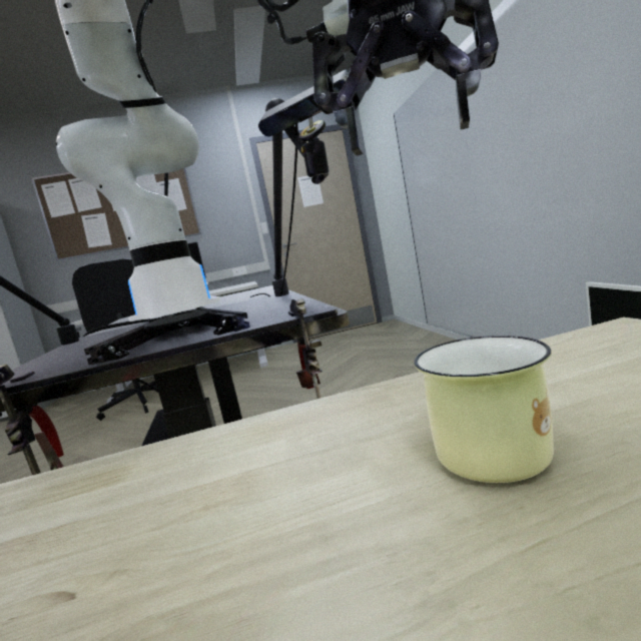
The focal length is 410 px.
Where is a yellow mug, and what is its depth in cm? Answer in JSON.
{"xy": [480, 426], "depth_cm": 27.6}
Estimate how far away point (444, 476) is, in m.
0.311
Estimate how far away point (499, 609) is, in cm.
19.7
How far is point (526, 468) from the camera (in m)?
0.278
